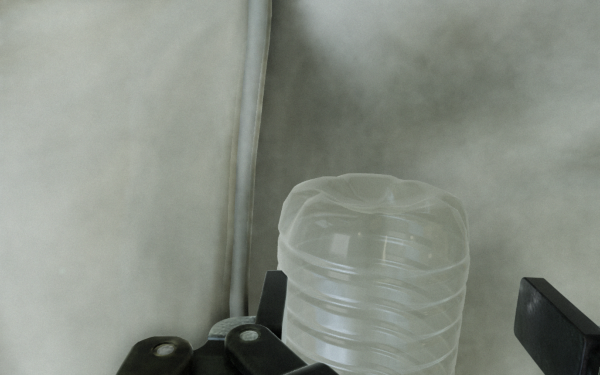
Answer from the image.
[request] what sideways move puts the gripper in line with point x=297, y=146? Answer in cm. Number only. Positive means right.
[reply] -3.5
[request] Which way should the end effector shift to line up with point x=354, y=95, left or right?
[reply] left
[request] Which direction and how far sideways to align the fingertips with point x=476, y=293? Answer in cm. Number only. Use signs: + is right.
[reply] +4.7
[request] Up or down, in the image from the gripper's camera, to point the fingers at point x=476, y=293?
[reply] down
[request] in my own camera frame should I move up or down so I'm pointing straight at point x=354, y=95
[reply] up
